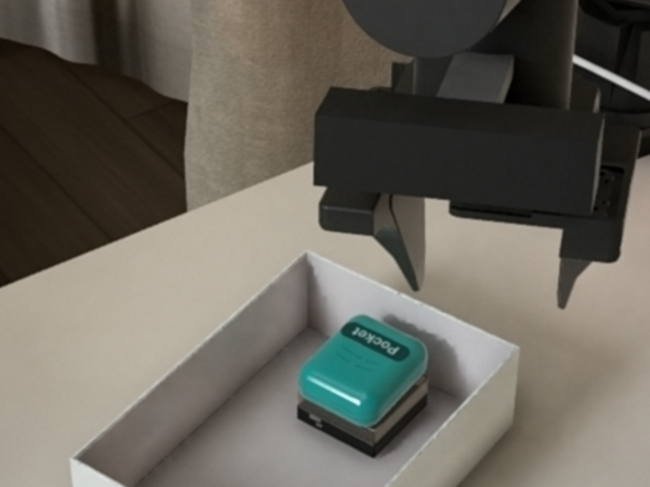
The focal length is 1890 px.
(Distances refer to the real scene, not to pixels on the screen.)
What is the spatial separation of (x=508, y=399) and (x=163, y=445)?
0.501ft

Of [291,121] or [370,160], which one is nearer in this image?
[370,160]

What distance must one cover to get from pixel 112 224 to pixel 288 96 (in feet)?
3.225

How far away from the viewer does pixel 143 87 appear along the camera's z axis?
235.2 cm

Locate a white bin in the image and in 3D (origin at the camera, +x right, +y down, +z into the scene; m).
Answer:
(208, 432), at (-0.052, 0.084, 0.841)

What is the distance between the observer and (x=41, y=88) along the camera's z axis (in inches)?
92.48

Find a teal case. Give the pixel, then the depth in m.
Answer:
(357,384), 0.809 m

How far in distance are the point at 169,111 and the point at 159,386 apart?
153.2 cm

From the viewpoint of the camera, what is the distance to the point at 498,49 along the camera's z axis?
656 mm

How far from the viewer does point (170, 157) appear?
2.240 metres

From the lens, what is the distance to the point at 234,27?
1.161 meters

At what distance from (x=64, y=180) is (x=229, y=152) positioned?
1.011 metres

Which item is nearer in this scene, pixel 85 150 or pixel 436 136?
pixel 436 136

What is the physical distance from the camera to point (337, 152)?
609 mm

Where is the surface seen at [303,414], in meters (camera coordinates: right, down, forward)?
(-0.009, 0.076, 0.842)

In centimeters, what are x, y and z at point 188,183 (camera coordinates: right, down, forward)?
(-9.1, -4.0, 125.7)

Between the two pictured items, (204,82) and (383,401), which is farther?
(204,82)

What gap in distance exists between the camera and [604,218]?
653 millimetres

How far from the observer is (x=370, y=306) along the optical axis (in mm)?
862
